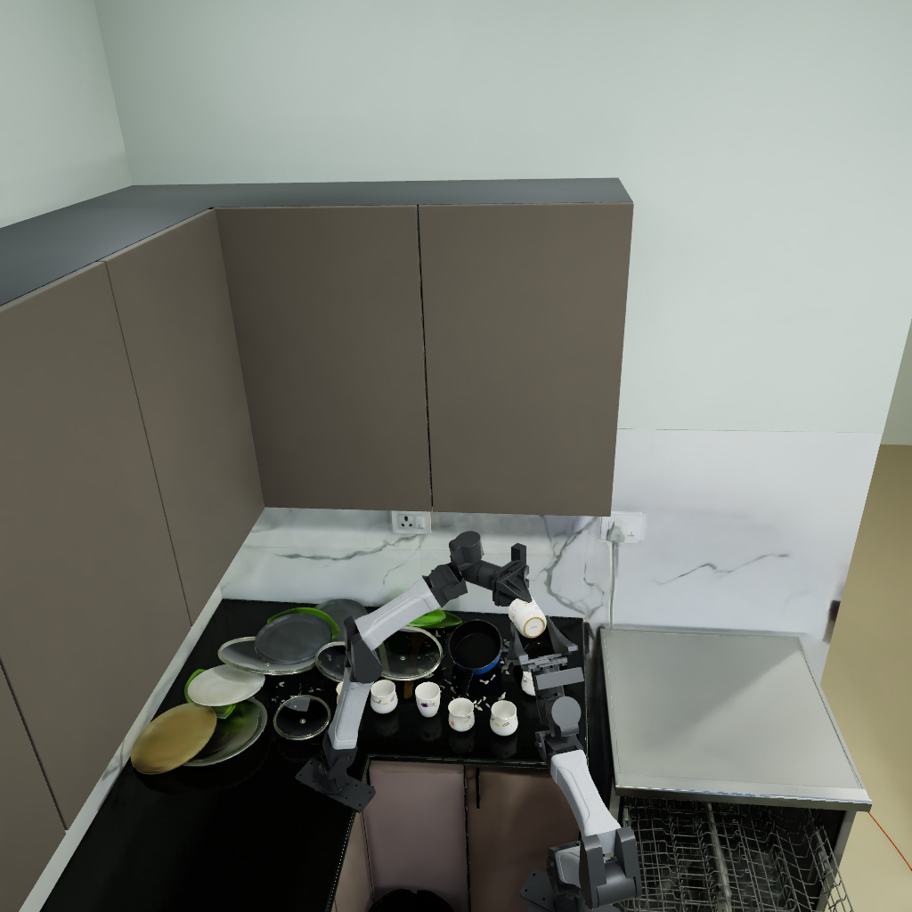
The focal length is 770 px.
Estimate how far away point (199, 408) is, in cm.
152.8
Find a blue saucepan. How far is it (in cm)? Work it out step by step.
Position in the image: (484, 651)
Endpoints: (454, 662), (501, 651)
Size in pixels = sqrt((501 - 454)^2 + (662 - 651)^2) = 48 px
Physical size ≈ 13.5 cm
Depth = focal length * physical size / size in pixels = 770 * 13.5 / 48 = 216.6 cm
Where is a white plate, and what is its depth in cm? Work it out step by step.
Position in the image: (242, 687)
Endpoints: (188, 685), (262, 685)
Size in pixels = 262 - 188 = 74 px
Physical size ≈ 20.5 cm
Depth = focal length * physical size / size in pixels = 770 * 20.5 / 74 = 213.3 cm
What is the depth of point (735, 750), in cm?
195.0
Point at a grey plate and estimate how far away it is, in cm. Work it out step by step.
Position in the image: (276, 640)
Endpoints: (254, 646), (332, 631)
Size in pixels = sqrt((332 - 254)^2 + (646 - 631)^2) = 79 px
Physical size ≈ 22.6 cm
Depth = focal length * physical size / size in pixels = 770 * 22.6 / 79 = 220.3 cm
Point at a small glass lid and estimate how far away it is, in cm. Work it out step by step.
Position in the image: (298, 715)
Endpoints: (273, 717), (330, 717)
Size in pixels = 330 - 273 = 57 px
Physical size ≈ 14.7 cm
Depth = focal length * physical size / size in pixels = 770 * 14.7 / 57 = 198.6 cm
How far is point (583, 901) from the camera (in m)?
1.574
